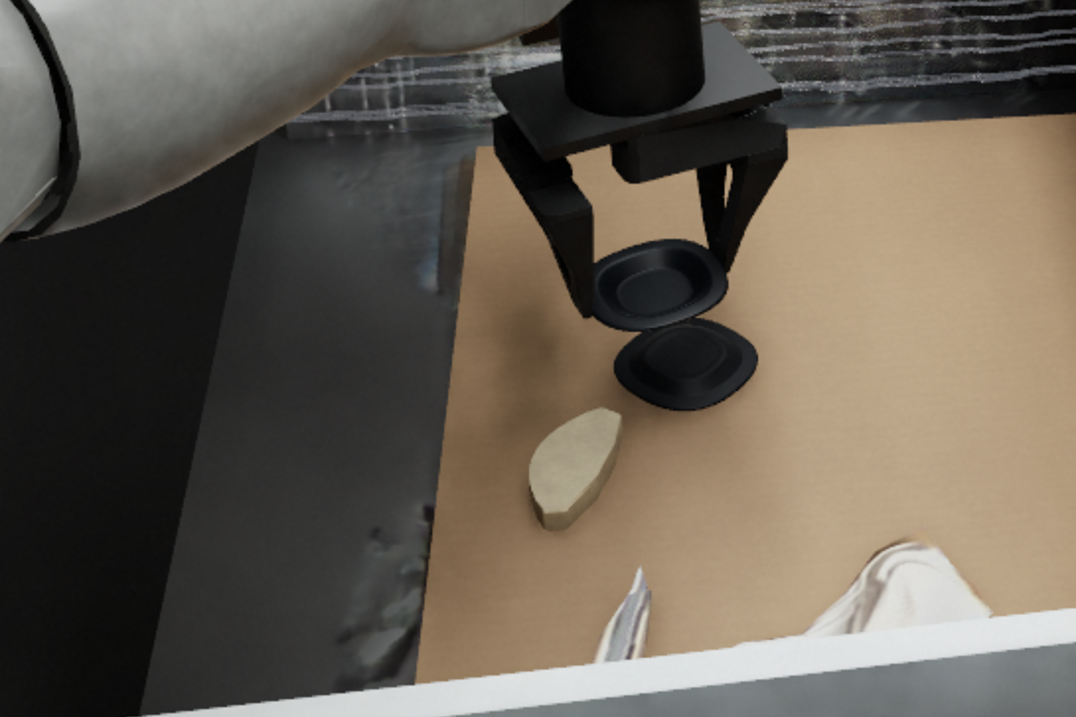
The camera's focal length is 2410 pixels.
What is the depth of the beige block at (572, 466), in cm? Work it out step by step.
True size ≈ 3.3 cm
Opposite edges: (537, 449), (605, 483)
Apparent size = √((605 - 537)² + (483 - 449)²) = 76 px
Distance = focal length · true size / apparent size = 2410 · 3.3 / 76 = 104.6 cm
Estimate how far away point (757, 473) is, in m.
1.011
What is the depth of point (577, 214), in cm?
95.6
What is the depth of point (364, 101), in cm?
125.1
